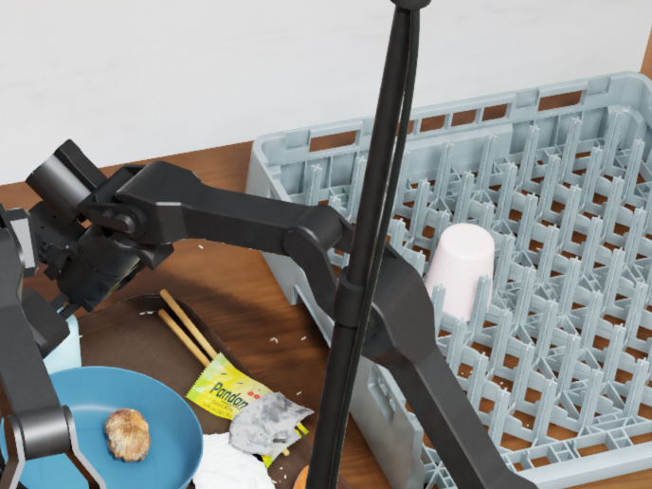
lens-to-black cable at [355, 358] distance: 2.20 meters
point [346, 156] observed depth: 3.08 meters
the brown food scrap at [133, 443] depth estimate: 2.74 meters
camera range to the grey dishwasher rack at [620, 96]: 3.18 meters
depth to point [503, 183]: 3.05 meters
depth at point [415, 162]: 3.11 meters
depth to point [559, 441]: 2.83 meters
camera range to point [538, 348]: 2.92 meters
